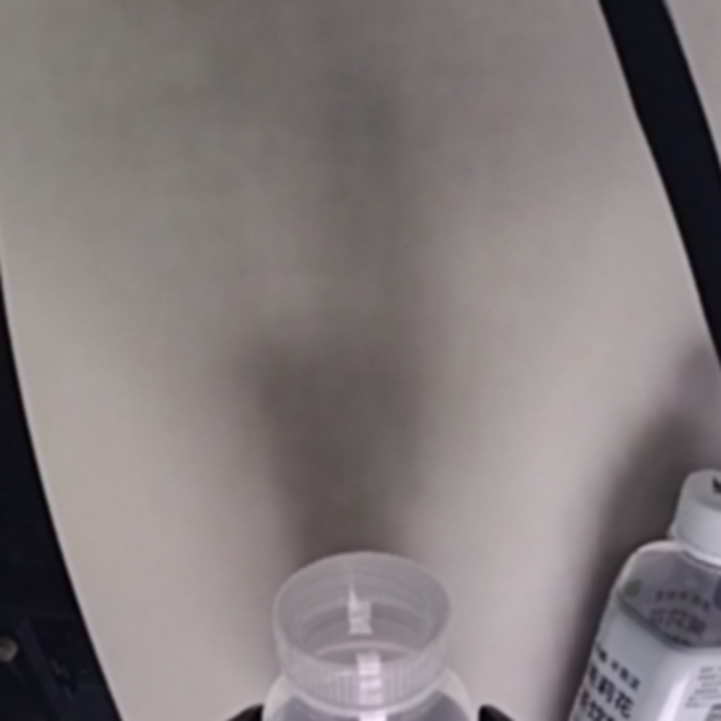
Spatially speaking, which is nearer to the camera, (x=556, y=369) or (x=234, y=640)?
(x=556, y=369)

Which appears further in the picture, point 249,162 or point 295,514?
point 295,514

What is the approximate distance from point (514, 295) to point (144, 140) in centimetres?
12.1

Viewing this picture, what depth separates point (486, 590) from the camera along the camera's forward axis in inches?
8.50

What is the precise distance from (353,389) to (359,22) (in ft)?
0.366

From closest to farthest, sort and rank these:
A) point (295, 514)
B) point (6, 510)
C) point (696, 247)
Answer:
1. point (696, 247)
2. point (295, 514)
3. point (6, 510)

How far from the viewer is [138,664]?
0.238 m

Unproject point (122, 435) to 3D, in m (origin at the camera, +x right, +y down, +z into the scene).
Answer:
(-0.082, 0.023, 0.205)

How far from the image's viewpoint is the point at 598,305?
183 mm

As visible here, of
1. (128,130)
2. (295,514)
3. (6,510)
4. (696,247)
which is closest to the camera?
(696,247)

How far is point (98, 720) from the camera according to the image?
50.28 inches

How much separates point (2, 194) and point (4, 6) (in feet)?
0.212

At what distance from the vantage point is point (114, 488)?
21.2cm

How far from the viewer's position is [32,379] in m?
0.201

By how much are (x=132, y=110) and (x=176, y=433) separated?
0.106 metres

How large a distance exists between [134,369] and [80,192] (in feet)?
0.199

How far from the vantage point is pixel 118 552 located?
220 mm

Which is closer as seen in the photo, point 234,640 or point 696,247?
point 696,247

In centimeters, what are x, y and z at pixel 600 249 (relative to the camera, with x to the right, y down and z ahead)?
(7.1, -3.5, 17.8)

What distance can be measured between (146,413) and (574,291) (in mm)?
143

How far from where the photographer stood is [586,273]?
0.181 m

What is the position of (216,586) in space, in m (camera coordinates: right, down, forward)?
(-0.056, 0.084, 0.222)

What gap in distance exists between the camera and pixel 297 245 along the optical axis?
7.24 inches
